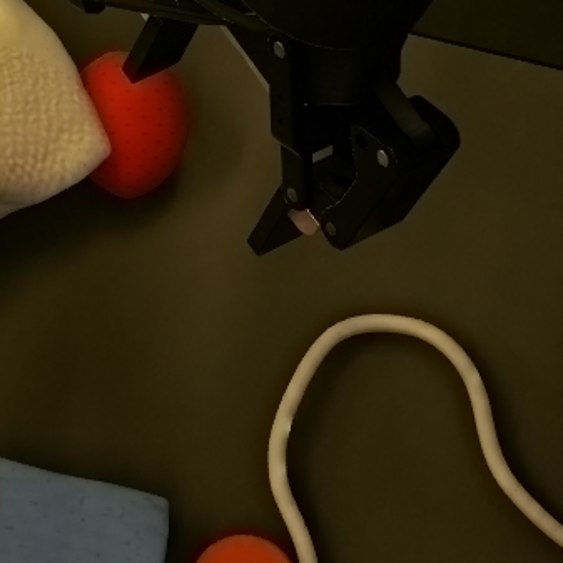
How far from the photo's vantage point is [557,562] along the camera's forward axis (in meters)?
1.695

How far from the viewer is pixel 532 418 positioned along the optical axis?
1715mm

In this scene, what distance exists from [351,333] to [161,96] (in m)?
0.108

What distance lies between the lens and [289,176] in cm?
158.0

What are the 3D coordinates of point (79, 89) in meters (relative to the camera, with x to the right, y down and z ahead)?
(-0.071, -0.068, 1.707)

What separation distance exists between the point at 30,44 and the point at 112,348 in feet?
0.367

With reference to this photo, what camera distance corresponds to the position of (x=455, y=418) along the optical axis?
67.48 inches

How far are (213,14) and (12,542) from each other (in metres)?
0.221

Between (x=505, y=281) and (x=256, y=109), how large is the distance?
0.111m

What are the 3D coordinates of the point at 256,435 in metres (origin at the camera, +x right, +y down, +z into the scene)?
(-0.009, 0.054, 1.709)

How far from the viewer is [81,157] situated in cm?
170.1

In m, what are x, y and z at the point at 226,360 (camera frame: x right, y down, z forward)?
(-0.020, 0.028, 1.719)

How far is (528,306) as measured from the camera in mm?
1731

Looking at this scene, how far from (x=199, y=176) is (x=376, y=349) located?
0.301 ft

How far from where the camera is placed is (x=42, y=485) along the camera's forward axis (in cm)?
167.6

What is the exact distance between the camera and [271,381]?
1.717 metres

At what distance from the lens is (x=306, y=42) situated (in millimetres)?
1518
